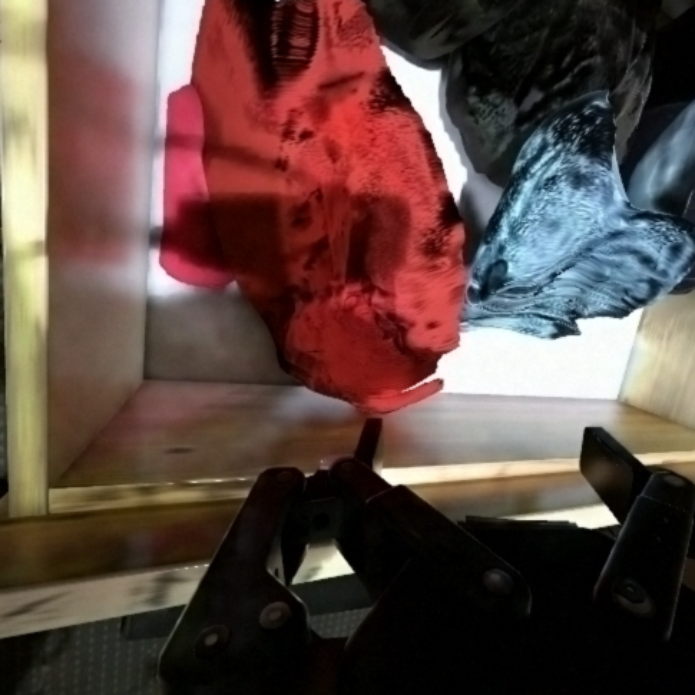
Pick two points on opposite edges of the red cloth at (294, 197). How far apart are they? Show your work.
Real size ≈ 15.8 cm
Opposite edges: (216, 226), (435, 147)
Size in the image = sqrt((435 - 216)^2 + (226 - 147)^2) = 233 px
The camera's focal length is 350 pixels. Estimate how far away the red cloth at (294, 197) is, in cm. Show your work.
Depth = focal length * real size / size in the image = 350 * 15.8 / 233 = 23.7 cm
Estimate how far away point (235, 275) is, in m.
0.263
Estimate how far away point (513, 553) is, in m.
0.081
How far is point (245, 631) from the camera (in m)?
0.062
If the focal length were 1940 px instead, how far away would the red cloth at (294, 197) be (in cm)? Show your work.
Depth = focal length * real size / size in the image = 1940 * 15.8 / 233 = 131.6 cm
